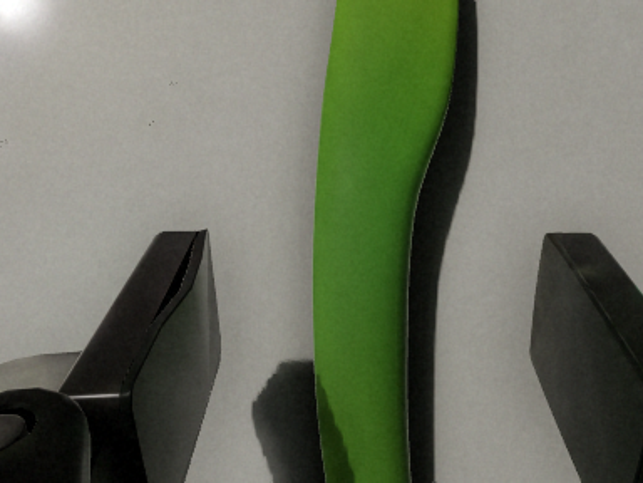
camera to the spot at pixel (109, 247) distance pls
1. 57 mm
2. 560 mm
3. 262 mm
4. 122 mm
4.
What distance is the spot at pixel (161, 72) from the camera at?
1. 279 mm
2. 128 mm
2.
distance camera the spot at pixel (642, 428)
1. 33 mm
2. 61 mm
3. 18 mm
2.
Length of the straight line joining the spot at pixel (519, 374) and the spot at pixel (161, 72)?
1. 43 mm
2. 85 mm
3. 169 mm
2.
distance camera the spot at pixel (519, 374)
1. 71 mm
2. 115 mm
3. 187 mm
2.
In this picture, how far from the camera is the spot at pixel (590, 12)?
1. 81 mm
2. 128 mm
2.
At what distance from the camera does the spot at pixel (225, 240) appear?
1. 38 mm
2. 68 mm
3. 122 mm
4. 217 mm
3.
